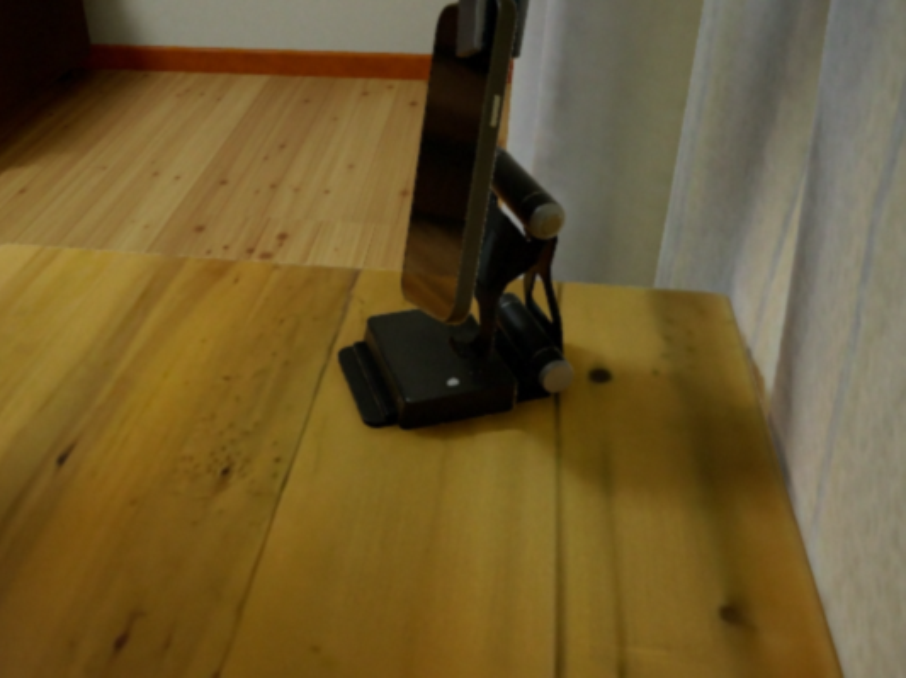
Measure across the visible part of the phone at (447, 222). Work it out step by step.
True span ≈ 13.7 cm
Endpoints: (434, 317), (471, 56)
Span in pixels = sqrt((471 - 434)^2 + (317 - 56)^2) = 264 px
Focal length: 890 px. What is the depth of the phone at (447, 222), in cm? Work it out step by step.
Distance = focal length * true span / span in pixels = 890 * 13.7 / 264 = 46.2 cm
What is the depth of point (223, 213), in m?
1.982
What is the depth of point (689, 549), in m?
0.446
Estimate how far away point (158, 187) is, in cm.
209.7
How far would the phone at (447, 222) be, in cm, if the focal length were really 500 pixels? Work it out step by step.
Distance = focal length * true span / span in pixels = 500 * 13.7 / 264 = 25.9 cm
